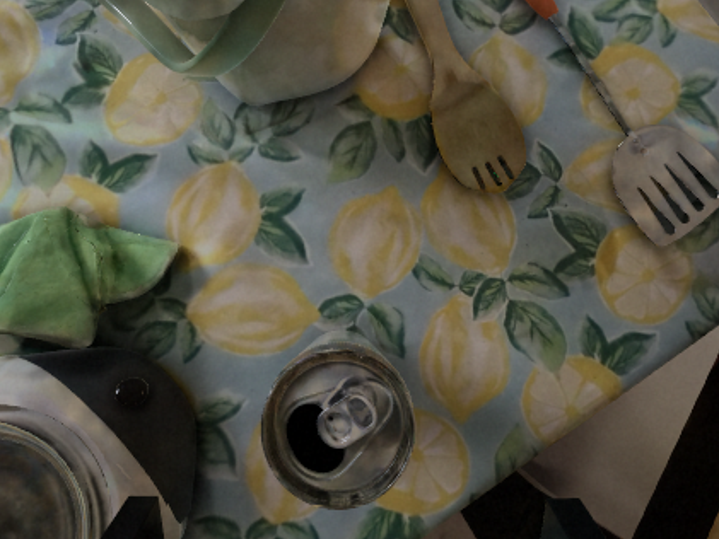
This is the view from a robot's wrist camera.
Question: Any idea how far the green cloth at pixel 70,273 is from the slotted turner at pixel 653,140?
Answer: about 43.4 cm

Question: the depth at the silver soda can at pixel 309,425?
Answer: about 16.0 cm

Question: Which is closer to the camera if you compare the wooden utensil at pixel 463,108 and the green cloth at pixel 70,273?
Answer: the green cloth

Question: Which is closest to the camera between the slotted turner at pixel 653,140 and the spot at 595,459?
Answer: the slotted turner at pixel 653,140

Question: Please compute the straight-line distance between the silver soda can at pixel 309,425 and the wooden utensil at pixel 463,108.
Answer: about 26.3 cm

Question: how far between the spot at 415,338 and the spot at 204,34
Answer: about 23.0 cm

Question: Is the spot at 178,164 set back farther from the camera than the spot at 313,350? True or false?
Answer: true

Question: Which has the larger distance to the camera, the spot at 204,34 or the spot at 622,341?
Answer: the spot at 622,341

